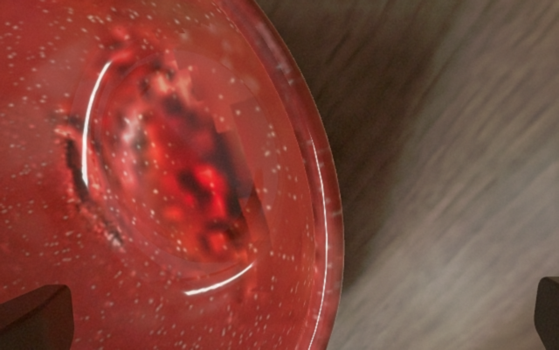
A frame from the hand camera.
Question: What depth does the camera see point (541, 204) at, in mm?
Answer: About 162 mm.

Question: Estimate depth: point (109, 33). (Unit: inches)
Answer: About 8 in.

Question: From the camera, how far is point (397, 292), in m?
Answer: About 0.19 m.

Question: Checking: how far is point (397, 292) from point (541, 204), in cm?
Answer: About 5 cm.

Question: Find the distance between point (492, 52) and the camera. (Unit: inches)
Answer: About 6 in.

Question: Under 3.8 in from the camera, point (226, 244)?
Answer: No.

